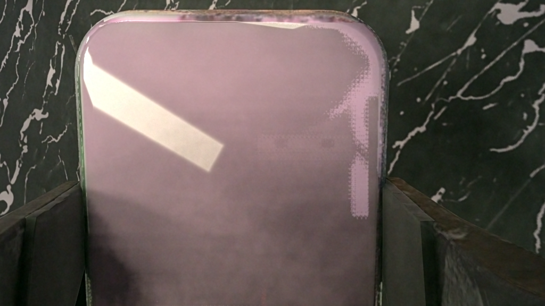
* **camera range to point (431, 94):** 28.5cm
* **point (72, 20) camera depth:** 46.1cm
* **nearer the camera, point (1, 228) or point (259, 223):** Point (1, 228)
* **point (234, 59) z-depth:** 13.2cm
